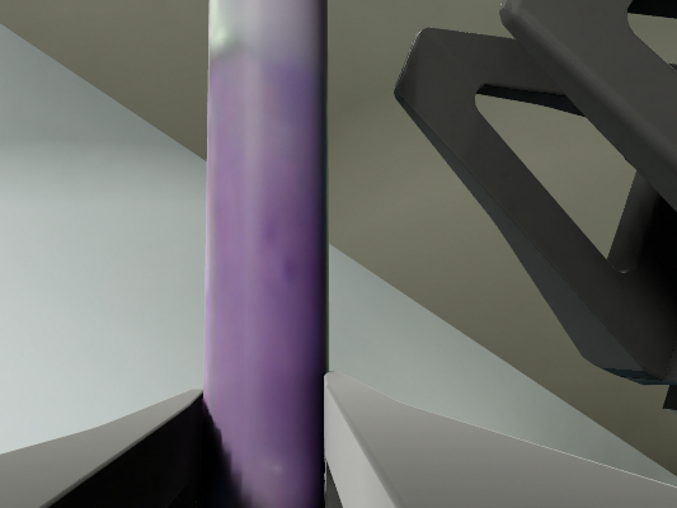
> What's the distance to the spot at [507, 385] from the camera position?
[1] 86.8 cm
[2] 54.2 cm
[2]
> For the spot at [621, 269] and the spot at [410, 283], which is farther from the camera?
[1] the spot at [410, 283]
[2] the spot at [621, 269]
[1]
> Distance of the spot at [621, 269] relative to the spot at [507, 385]?
[1] 38.9 cm
[2] 18.4 cm
[3] 56.6 cm
[4] 26.8 cm
[1]
> 20 cm — is the spot at [252, 216] closer than that to the camera?
[1] Yes
[2] No
[1]
> Estimate the real-world distance between the spot at [252, 216] and the spot at [42, 450].
[1] 8.5 cm
[2] 4.5 cm
[3] 15.9 cm
[2]
> What's the distance from my viewpoint to the spot at [0, 288]?
[1] 38.9 cm
[2] 27.8 cm
[3] 54.6 cm
[4] 76.5 cm
[2]
